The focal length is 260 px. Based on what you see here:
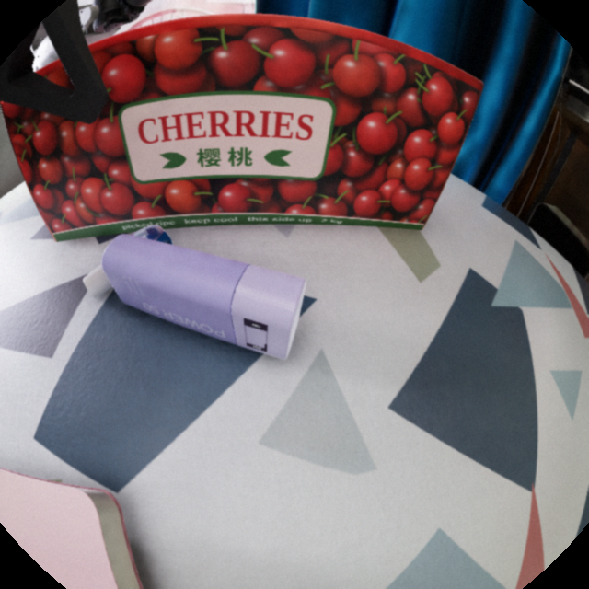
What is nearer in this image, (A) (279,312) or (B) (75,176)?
(A) (279,312)

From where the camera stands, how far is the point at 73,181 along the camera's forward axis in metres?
0.104

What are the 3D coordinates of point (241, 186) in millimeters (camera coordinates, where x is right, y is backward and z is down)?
(-30, -134, -61)

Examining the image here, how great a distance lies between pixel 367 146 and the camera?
0.122 m

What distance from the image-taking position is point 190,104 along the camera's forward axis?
9.1 centimetres

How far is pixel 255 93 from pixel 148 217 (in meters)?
0.098

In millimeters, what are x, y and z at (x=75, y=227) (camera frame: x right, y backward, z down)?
(-154, -130, -47)

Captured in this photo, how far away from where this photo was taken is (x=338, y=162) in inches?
5.07

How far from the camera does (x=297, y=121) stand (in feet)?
0.351

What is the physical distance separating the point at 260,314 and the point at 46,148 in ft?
0.538

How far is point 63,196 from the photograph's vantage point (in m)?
0.109

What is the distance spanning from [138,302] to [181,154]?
0.078 meters

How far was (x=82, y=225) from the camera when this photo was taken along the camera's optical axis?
130 mm

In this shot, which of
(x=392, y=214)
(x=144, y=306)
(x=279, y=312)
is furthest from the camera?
(x=392, y=214)

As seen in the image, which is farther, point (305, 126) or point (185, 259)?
point (305, 126)

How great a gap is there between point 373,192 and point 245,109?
9.1cm

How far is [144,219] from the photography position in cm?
13.9
